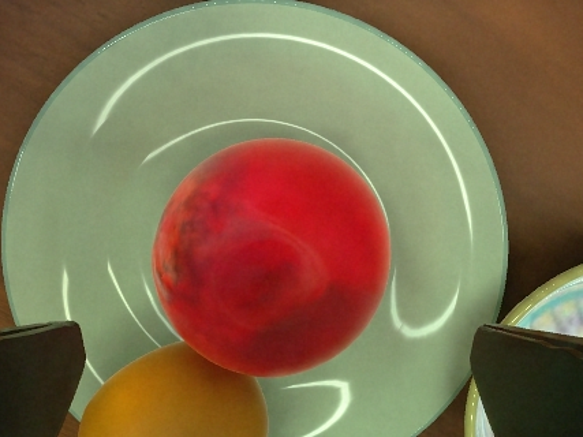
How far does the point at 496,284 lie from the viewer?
20.1 cm

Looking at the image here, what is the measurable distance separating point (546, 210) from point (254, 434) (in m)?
0.14

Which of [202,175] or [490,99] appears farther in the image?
[490,99]

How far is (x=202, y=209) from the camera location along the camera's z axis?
0.490ft

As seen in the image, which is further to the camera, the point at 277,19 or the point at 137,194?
the point at 137,194

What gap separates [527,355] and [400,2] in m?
0.16

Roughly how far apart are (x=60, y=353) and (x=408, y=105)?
0.14 m

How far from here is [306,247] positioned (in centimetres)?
14.4

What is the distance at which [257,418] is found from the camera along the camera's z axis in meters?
0.18

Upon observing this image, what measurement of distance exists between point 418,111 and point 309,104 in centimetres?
4.0

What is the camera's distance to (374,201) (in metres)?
0.17

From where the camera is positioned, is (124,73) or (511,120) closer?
(124,73)

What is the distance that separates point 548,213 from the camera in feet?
0.73

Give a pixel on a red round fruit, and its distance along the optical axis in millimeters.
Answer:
[309,249], 144 millimeters

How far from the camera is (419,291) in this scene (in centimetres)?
21.1

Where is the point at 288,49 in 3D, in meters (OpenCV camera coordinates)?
(-0.001, -0.059, 0.190)

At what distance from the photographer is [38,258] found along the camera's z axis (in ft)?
0.66

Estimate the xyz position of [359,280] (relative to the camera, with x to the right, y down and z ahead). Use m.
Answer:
(0.019, 0.017, 0.151)
